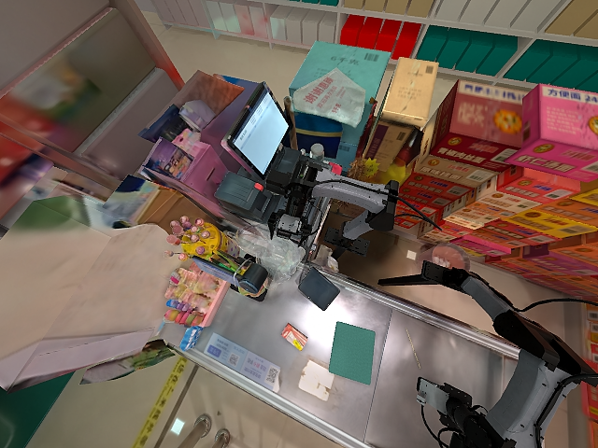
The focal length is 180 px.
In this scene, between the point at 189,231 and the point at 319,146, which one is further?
the point at 319,146

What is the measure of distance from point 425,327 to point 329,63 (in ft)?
3.98

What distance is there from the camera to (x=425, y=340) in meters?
0.75

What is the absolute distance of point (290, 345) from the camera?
0.74 m

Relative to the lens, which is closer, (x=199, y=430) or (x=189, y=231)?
(x=189, y=231)

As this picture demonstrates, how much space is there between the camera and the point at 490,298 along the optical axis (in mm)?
543

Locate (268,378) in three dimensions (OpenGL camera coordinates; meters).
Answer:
(-0.119, -0.606, -0.709)

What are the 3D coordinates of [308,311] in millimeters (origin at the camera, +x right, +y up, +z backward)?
(42, -377, -781)

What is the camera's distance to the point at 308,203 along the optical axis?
802mm

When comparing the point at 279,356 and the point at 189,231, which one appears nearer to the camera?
the point at 189,231

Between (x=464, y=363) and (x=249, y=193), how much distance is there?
111.4cm

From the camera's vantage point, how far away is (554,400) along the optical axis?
0.35 m

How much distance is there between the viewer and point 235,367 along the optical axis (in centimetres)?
72.8

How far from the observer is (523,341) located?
15.69 inches

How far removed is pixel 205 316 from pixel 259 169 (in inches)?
25.23

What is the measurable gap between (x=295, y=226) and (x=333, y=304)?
48.4 centimetres

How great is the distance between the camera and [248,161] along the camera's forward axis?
64.3 centimetres
